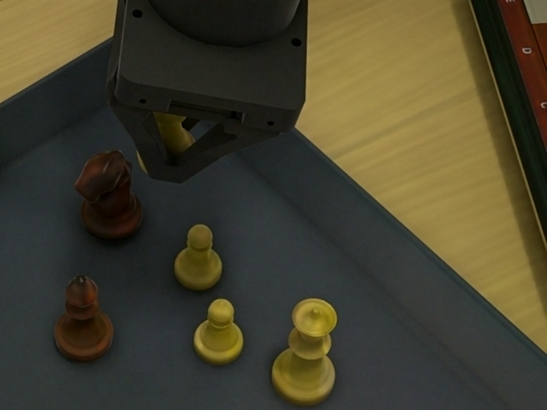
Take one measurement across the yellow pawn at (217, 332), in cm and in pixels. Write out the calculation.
True size ≈ 2.0 cm
Edge pixels: (193, 341), (237, 326)
Size in the image = √((237 - 193)² + (341 - 326)²) = 46 px
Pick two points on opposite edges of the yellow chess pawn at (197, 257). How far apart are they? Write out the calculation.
True size ≈ 2.0 cm
Edge pixels: (174, 265), (215, 252)
Size in the image = √((215 - 174)² + (265 - 252)²) = 43 px
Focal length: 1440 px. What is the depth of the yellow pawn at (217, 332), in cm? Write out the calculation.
Depth = focal length · true size / size in the image = 1440 · 2.0 / 46 = 62.6 cm
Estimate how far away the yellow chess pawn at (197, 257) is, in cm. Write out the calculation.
Depth = focal length · true size / size in the image = 1440 · 2.0 / 43 = 67.0 cm
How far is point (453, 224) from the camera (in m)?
0.675
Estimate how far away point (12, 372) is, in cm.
62.5
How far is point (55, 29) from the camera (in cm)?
74.3
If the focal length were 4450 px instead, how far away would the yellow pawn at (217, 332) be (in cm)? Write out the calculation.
Depth = focal length · true size / size in the image = 4450 · 2.0 / 46 = 193.5 cm
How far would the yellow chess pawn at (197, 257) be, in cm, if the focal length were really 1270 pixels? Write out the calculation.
Depth = focal length · true size / size in the image = 1270 · 2.0 / 43 = 59.1 cm
